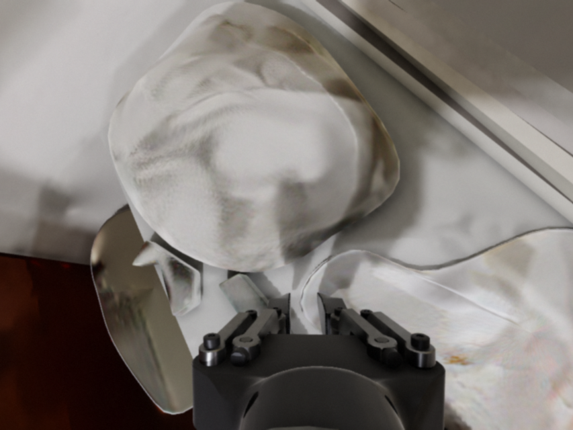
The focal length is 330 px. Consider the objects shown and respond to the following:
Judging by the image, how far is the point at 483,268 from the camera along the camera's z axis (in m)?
0.207

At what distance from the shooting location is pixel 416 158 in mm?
243

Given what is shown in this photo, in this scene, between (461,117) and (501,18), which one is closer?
(501,18)

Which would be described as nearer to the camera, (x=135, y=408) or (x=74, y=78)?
(x=74, y=78)

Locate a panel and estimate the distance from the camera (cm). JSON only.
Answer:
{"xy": [472, 93], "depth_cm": 19.7}

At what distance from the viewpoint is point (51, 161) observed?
51.8 centimetres

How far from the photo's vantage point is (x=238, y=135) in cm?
20.3

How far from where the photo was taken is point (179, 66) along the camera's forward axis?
254 mm

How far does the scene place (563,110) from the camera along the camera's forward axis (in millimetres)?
149

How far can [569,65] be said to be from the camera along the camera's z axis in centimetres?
14.2

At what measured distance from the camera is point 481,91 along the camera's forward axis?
18.9cm

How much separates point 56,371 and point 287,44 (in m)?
0.706

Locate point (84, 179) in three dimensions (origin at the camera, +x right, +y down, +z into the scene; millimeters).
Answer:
(-373, -66, 582)

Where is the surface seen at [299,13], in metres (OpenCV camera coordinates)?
(0.012, -0.194, 0.315)

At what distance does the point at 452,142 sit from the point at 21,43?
19.09 inches

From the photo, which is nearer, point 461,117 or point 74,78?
point 461,117

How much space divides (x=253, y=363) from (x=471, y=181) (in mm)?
191

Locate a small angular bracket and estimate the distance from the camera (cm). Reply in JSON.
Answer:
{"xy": [177, 291], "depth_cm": 26.1}

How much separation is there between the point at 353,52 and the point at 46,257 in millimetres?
751
